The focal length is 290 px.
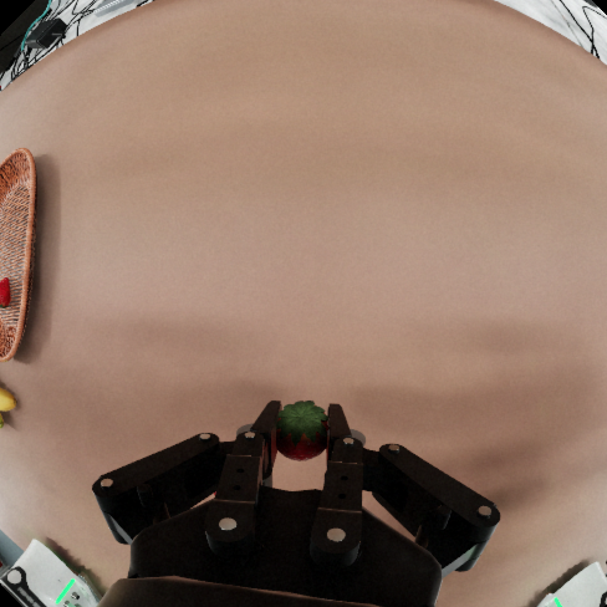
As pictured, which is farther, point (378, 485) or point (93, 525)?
point (93, 525)

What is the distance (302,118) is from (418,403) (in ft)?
0.857

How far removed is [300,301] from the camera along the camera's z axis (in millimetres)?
218

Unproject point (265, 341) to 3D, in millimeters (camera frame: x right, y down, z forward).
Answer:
(-30, 29, 221)

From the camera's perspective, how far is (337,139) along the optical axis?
212 millimetres

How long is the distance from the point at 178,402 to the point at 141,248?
0.142m

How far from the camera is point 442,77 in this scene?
202 millimetres

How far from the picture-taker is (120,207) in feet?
0.750

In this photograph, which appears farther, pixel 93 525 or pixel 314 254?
pixel 93 525

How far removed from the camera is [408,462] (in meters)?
0.092

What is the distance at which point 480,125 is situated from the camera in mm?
201

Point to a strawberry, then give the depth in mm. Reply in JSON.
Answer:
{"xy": [306, 428], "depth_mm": 130}

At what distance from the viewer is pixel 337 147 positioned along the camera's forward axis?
0.212 metres

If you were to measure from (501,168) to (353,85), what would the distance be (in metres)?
0.158

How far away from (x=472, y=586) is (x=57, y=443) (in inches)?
23.95

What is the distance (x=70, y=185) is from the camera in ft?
0.769

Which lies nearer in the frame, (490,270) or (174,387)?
(490,270)

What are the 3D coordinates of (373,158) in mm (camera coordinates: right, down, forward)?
(57, -120, 211)

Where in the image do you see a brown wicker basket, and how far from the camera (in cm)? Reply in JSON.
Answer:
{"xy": [13, 220], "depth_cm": 24.1}
